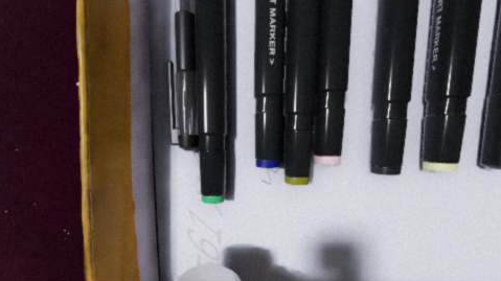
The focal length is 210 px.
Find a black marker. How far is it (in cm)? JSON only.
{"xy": [274, 42], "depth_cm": 9.6}
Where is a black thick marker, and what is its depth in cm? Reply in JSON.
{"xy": [397, 53], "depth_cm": 9.5}
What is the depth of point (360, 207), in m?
0.118
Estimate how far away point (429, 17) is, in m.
0.107
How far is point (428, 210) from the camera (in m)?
0.117
